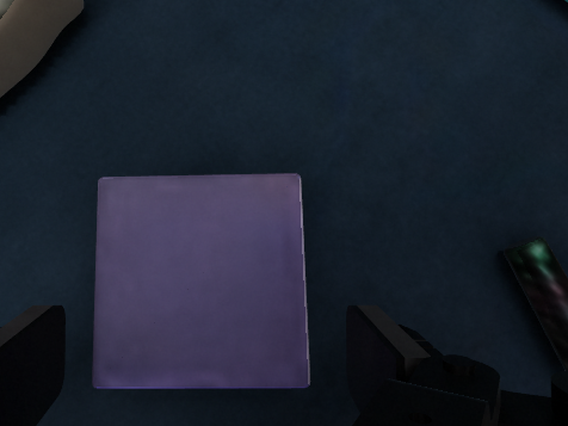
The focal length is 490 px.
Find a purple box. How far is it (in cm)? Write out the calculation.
Position in the image: (165, 291)
Edges: (197, 175), (201, 388)
Size in the image = √((201 − 197)² + (388 − 175)²) = 213 px
Actual size ≈ 4.9 cm
Distance = focal length × actual size / size in the image = 490 × 4.9 / 213 = 11.3 cm
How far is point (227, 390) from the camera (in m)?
0.159
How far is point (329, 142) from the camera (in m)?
0.178
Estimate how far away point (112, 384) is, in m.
0.113
